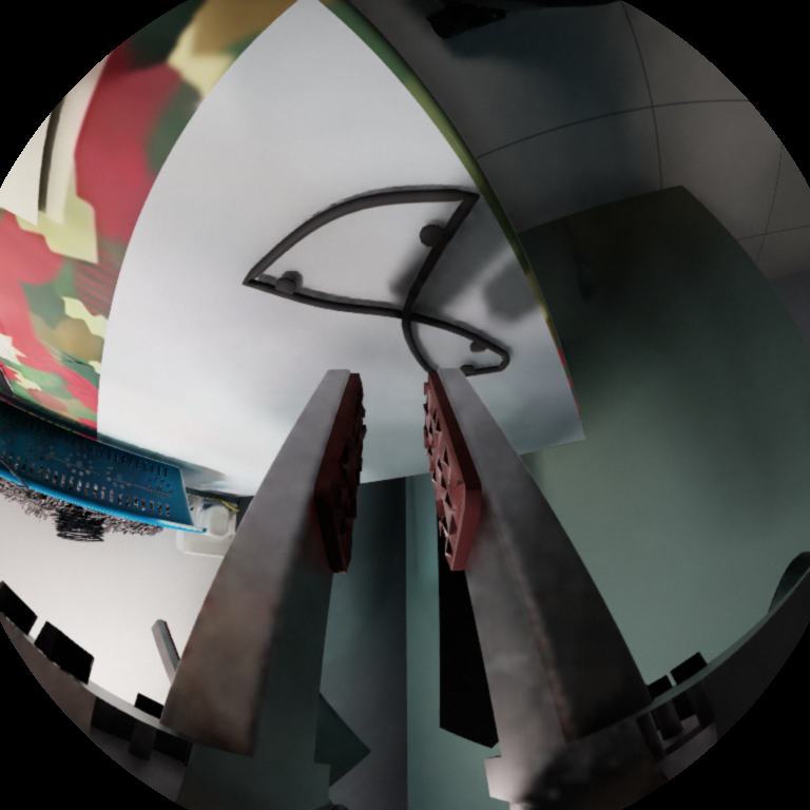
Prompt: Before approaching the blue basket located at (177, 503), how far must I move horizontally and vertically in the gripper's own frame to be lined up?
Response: Left: 20.9cm, then down: 15.5cm

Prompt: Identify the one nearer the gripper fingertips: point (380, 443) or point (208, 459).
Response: Point (380, 443)

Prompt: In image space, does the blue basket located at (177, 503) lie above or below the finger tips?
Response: Below

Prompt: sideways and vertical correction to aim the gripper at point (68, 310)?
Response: Left: 11.7cm, then up: 3.5cm

